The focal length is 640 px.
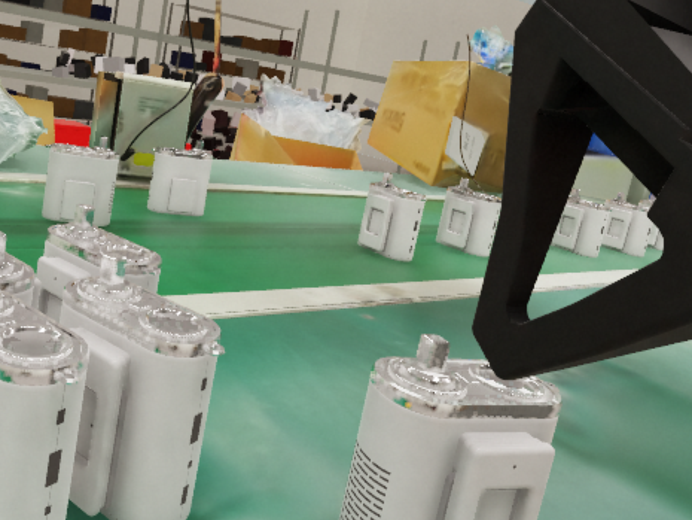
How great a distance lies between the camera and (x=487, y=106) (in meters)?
1.47

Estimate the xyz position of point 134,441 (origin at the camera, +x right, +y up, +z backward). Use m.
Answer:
(-0.081, -0.067, -0.234)

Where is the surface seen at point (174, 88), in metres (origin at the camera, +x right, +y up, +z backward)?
(-0.262, 0.255, -0.898)

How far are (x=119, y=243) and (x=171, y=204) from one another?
44.7 centimetres

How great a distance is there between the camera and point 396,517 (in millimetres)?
247

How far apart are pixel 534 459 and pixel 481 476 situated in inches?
0.83

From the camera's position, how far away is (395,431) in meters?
0.24

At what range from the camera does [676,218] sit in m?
0.11

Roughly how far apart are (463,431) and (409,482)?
2.5 cm

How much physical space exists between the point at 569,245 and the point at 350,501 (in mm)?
899

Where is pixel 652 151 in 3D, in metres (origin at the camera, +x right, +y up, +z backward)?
(0.048, 0.019, -0.123)

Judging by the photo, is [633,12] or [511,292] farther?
[511,292]

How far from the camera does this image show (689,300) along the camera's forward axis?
0.11 meters

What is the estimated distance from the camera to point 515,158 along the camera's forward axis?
14.7cm

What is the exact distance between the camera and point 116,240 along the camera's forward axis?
329mm

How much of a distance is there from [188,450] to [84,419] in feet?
0.14

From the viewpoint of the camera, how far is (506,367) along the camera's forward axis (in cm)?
16.2

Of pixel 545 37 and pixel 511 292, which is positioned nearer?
pixel 545 37

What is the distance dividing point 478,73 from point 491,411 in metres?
1.25

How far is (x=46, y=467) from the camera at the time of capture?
194mm
